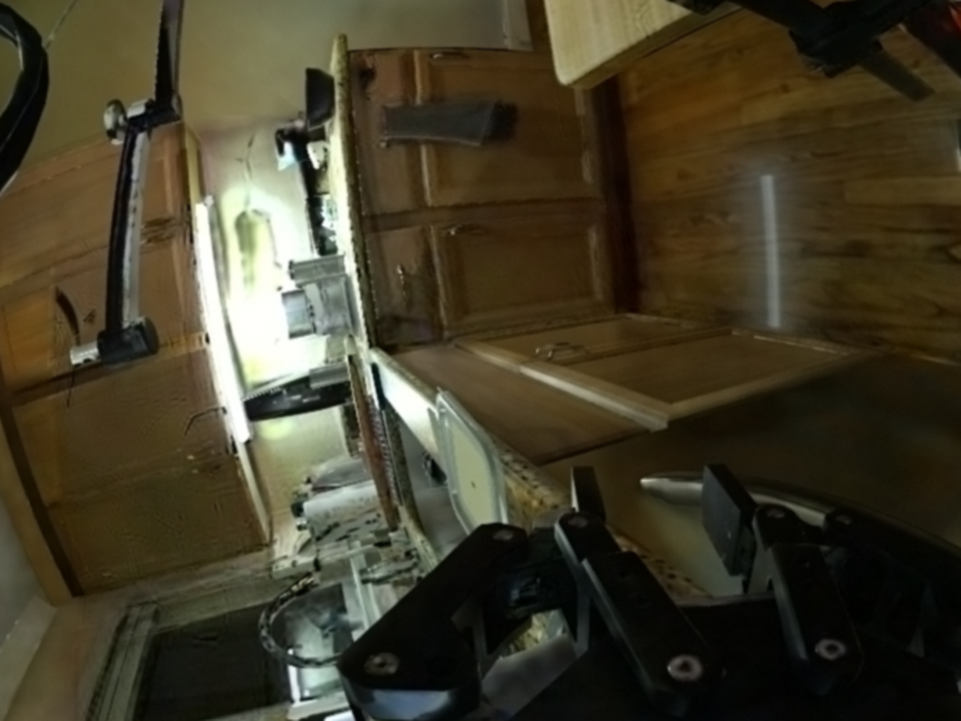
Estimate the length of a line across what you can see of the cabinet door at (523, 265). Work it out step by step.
Physical span ≈ 30.7 cm
Opposite edges: (518, 217), (530, 320)
Span in the image = √((530 − 518)² + (320 − 217)²) = 104 px
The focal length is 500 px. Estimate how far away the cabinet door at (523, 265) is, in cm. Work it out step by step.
Depth = focal length × physical span ÷ span in the image = 500 × 30.7 ÷ 104 = 147.6 cm
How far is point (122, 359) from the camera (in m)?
0.238
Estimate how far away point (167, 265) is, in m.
1.191
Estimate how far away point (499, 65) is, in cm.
121.4
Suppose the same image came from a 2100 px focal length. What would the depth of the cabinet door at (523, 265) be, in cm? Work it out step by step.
Depth = focal length × physical span ÷ span in the image = 2100 × 30.7 ÷ 104 = 619.9 cm
